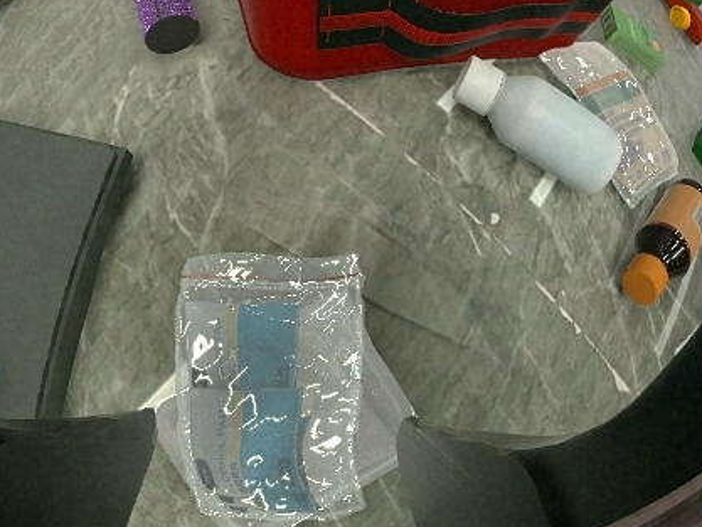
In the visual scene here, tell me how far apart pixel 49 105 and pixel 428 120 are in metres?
0.236

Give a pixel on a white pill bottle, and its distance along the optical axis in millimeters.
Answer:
(539, 110), 179 millimeters

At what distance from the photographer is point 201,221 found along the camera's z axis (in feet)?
0.613

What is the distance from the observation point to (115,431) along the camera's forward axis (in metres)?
0.086

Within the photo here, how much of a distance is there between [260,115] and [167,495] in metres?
0.210

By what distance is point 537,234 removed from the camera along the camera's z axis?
8.42 inches

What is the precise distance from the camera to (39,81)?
7.18 inches

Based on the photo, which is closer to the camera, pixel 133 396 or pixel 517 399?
pixel 133 396

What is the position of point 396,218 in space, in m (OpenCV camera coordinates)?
(0.024, -0.023, 0.202)

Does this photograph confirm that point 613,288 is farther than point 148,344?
Yes

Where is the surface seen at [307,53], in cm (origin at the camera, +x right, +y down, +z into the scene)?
(-2.0, -10.9, 18.4)

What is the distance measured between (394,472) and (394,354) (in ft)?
0.204

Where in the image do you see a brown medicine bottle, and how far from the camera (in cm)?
(679,212), 19.3 cm

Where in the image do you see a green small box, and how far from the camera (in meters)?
(618,27), 0.239 meters

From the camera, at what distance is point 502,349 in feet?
0.658

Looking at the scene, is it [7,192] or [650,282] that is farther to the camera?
[650,282]

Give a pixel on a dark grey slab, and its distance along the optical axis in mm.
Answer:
(5, 244), 145 mm

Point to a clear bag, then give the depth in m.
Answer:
(273, 325), 0.158 m

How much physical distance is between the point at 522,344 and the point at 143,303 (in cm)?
20.0

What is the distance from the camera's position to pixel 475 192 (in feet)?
0.693

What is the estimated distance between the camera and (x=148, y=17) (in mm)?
167

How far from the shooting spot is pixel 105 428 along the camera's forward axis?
0.263 ft
